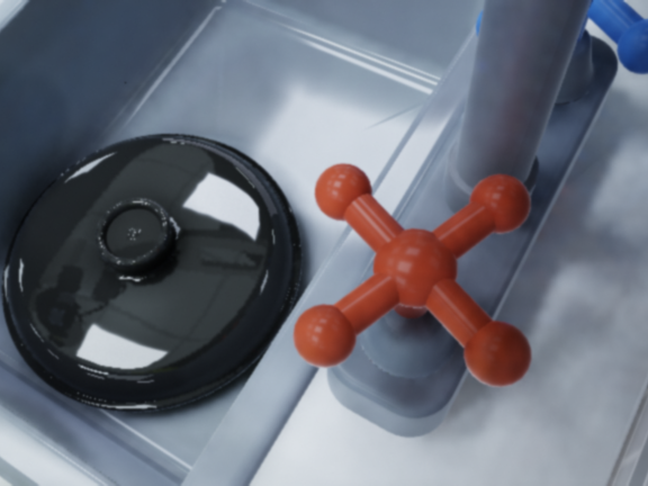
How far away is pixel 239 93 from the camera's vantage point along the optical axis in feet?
1.121

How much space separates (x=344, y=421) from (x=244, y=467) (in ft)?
0.097

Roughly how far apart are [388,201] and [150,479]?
11.6cm

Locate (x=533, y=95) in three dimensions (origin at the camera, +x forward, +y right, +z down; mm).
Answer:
(151, 43, -30)

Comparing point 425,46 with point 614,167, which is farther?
point 425,46

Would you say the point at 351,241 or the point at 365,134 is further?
the point at 365,134

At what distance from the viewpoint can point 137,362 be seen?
0.867 feet

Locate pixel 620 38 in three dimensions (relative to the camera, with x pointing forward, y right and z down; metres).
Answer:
(0.182, 0.073, -0.050)

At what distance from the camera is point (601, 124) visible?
0.237 m

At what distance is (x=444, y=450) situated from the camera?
0.194 meters

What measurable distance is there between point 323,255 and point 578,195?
0.109m

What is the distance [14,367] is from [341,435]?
0.154m

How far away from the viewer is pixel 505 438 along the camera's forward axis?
19.4 cm

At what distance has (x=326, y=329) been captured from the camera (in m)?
0.145

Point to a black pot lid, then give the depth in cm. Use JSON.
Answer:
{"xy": [146, 248], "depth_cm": 27.2}

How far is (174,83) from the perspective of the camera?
0.347 m

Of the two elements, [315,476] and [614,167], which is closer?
[315,476]

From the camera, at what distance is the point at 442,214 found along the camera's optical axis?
0.200m
